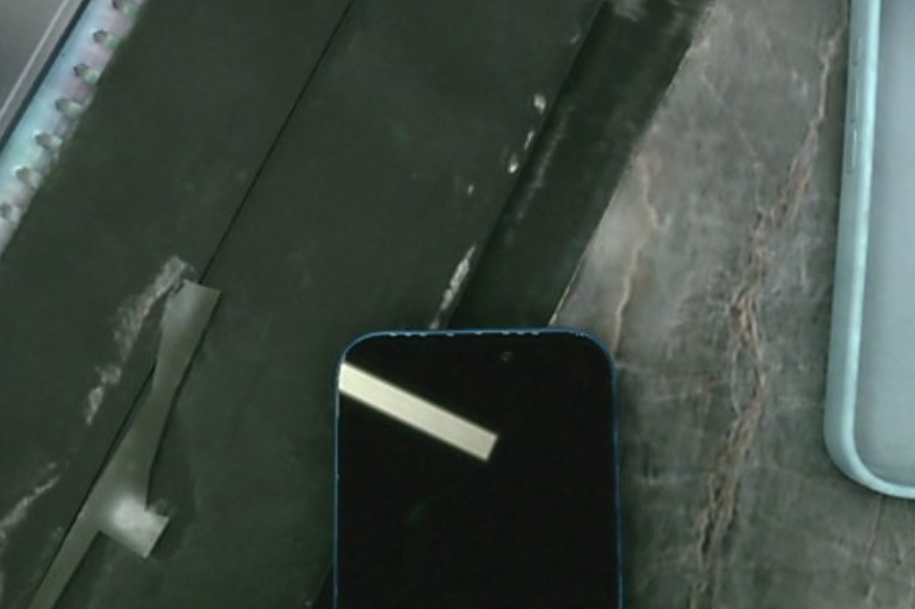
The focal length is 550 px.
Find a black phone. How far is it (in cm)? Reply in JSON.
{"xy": [468, 478], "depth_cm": 13.7}
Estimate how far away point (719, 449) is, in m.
0.148
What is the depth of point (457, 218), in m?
0.153
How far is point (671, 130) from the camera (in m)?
0.157
